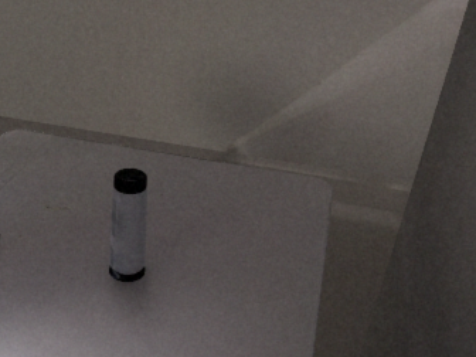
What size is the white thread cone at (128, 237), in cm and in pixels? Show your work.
True size ≈ 13.4 cm
Edge pixels: (127, 281), (130, 168)
Apparent size = √((130 − 127)² + (281 − 168)²) = 113 px
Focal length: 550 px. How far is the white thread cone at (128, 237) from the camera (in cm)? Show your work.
Distance from the camera = focal length × true size ÷ apparent size = 550 × 13.4 ÷ 113 = 65.2 cm
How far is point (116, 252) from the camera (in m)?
0.626
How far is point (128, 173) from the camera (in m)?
0.600
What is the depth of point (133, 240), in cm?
61.3
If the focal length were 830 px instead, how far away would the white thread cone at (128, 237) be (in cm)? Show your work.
Distance from the camera = focal length × true size ÷ apparent size = 830 × 13.4 ÷ 113 = 98.4 cm
